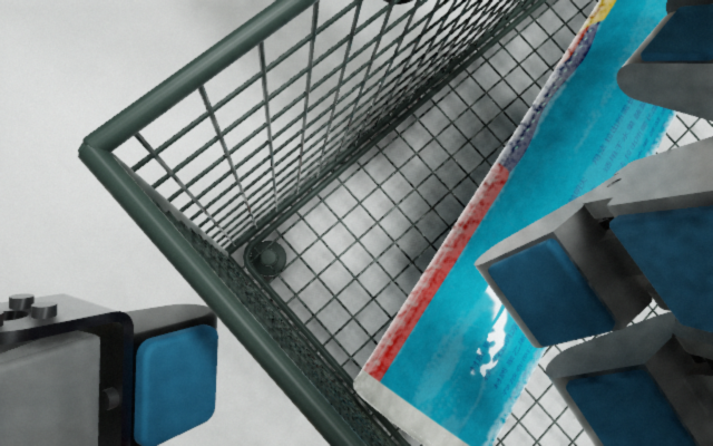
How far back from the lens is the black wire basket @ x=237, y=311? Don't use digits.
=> Seven centimetres.
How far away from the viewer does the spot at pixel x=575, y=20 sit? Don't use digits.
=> Twenty-eight centimetres.
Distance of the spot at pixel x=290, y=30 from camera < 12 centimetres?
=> No.
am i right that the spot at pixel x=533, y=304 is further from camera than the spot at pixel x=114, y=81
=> No.
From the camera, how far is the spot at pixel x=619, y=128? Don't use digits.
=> Twenty centimetres.
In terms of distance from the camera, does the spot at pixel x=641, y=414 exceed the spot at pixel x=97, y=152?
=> Yes.
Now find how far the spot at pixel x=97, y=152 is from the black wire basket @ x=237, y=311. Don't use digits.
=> Three centimetres.
